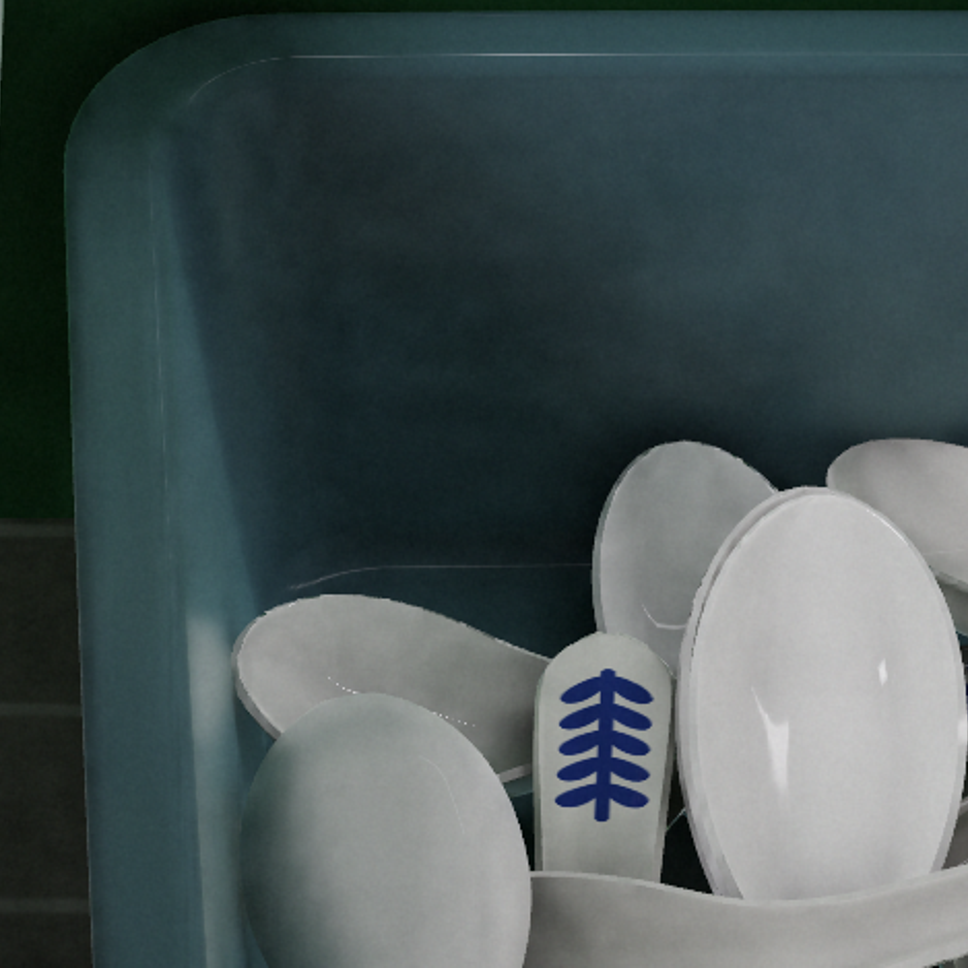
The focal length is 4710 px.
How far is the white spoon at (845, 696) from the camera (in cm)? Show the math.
True size ≈ 3.9 cm
Opposite edges: (689, 696), (965, 696)
Apparent size = 965 - 689 = 276 px
Depth = focal length · true size / apparent size = 4710 · 3.9 / 276 = 66.6 cm
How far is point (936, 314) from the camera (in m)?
0.738
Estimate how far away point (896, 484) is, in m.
0.744
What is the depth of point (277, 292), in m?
0.720
